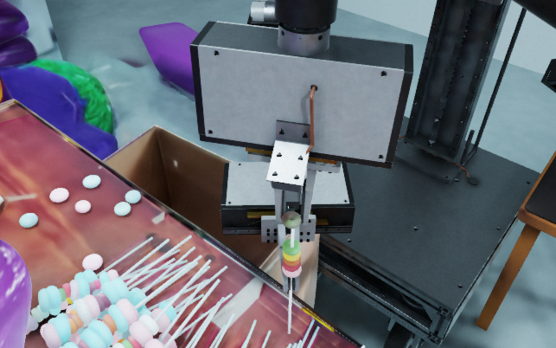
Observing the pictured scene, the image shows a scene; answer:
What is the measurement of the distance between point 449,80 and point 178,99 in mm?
1358

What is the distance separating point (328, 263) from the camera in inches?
44.28

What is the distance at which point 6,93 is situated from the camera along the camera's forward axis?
4.877 ft

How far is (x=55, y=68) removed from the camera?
6.558ft

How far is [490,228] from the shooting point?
1.082 metres

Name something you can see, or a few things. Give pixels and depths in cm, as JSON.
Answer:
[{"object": "candy skewer", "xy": [148, 325], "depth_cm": 48.4}]

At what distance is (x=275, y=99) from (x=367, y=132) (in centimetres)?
7.1

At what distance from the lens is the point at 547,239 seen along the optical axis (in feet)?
5.115

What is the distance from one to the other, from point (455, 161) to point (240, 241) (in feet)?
1.961

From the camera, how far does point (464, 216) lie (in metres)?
1.110

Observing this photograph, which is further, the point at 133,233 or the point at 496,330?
the point at 496,330

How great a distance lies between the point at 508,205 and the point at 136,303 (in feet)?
3.072

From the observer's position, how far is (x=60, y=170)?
78.5 cm

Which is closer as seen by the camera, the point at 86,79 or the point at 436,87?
the point at 436,87

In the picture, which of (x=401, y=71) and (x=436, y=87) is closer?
(x=401, y=71)

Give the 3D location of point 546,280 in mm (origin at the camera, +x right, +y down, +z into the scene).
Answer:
(806, 320, 1432)

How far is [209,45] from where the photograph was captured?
332 millimetres

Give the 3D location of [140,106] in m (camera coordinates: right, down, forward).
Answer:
(-0.599, -0.293, 2.105)
